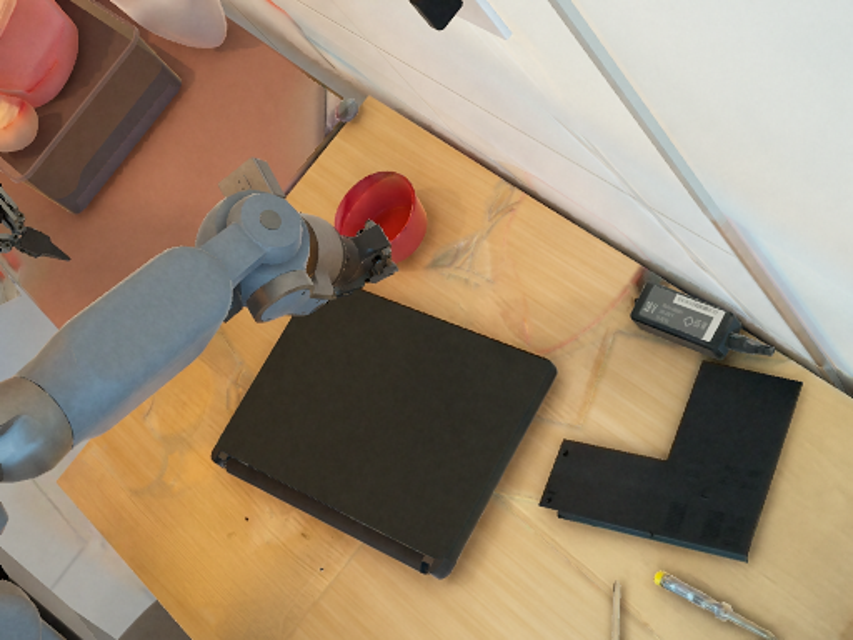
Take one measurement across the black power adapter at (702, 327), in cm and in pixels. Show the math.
Actual size ≈ 4.6 cm
Edge pixels: (694, 350), (712, 305)
Size in pixels = √((712 − 694)² + (350 − 305)²) = 48 px
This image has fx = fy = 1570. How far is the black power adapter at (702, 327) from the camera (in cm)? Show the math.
Depth = focal length × actual size / size in pixels = 1570 × 4.6 / 48 = 150.5 cm
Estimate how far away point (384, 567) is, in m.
1.574
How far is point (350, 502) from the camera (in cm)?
159.0
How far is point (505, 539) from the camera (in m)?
1.519
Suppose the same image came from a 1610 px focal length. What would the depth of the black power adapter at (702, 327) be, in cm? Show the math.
Depth = focal length × actual size / size in pixels = 1610 × 4.6 / 48 = 154.3 cm
